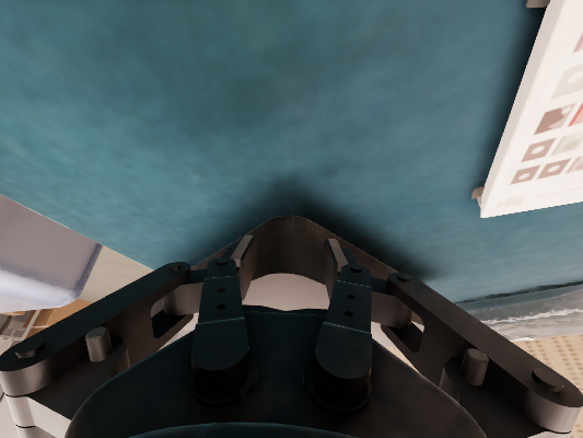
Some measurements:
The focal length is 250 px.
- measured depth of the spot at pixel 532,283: 35.0 cm
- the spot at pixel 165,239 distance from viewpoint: 25.4 cm
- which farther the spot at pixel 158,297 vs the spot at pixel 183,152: the spot at pixel 183,152
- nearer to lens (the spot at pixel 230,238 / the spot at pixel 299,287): the spot at pixel 299,287
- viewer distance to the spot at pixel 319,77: 11.9 cm
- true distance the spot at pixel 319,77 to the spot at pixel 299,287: 12.1 cm
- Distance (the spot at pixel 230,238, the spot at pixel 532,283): 40.8 cm
